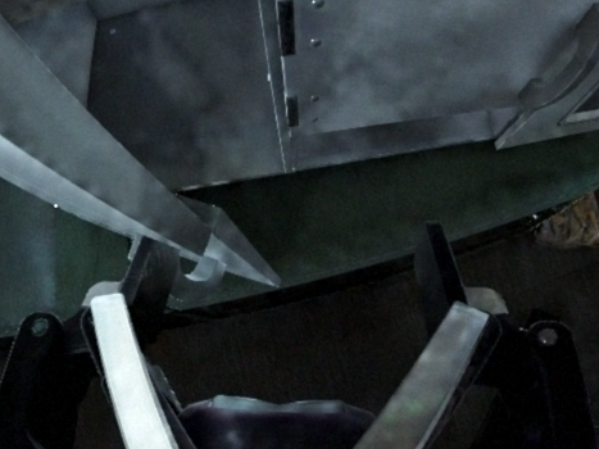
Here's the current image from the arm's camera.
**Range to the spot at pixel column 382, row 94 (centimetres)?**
27.7cm

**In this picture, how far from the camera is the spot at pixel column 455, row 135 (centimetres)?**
43.2cm

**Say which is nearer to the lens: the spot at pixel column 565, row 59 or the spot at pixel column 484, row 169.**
The spot at pixel column 565, row 59

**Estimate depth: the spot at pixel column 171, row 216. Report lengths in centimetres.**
8.8cm

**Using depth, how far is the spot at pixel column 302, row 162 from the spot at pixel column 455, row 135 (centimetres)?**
17.9cm

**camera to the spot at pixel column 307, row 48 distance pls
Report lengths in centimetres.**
21.1cm

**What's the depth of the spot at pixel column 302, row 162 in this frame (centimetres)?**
43.0cm

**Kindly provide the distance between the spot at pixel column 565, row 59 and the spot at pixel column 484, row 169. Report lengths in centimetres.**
22.6cm

